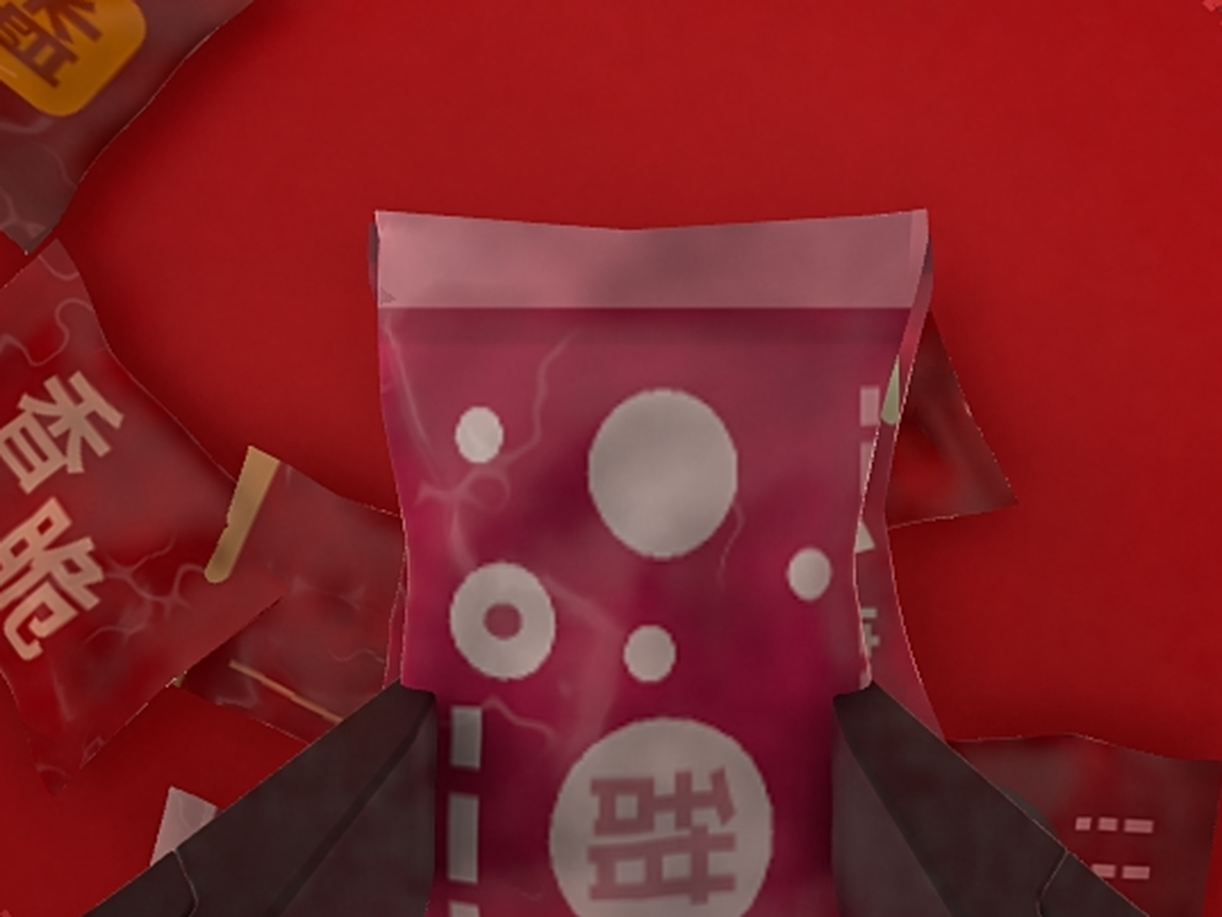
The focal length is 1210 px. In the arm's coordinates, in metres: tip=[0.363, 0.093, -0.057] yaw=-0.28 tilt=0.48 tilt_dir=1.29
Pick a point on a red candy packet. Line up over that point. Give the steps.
Red candy packet: at (60, 449)
Spot straight below the gripper: (630, 701)
Error right in the image ≈ -0.081 m
Error up in the image ≈ 0.031 m
Image right, in the arm's axes = (cos(yaw), sin(yaw)) = (cos(-0.28), sin(-0.28)) = (0.961, -0.276)
Image up, in the arm's axes = (-sin(yaw), cos(yaw)) = (0.276, 0.961)
Move = error right × image right + error up × image up = -0.081 × (0.961, -0.276) + 0.031 × (0.276, 0.961) = (-0.069, 0.052) m
Goal = tip + move = (0.363, 0.093) + (-0.069, 0.052) = (0.294, 0.145) m
Distance to move = √((-0.069)² + 0.052²) = 0.086 m
Lined up already (within 0.02 m)? 0.086 ≥ 0.02, so no
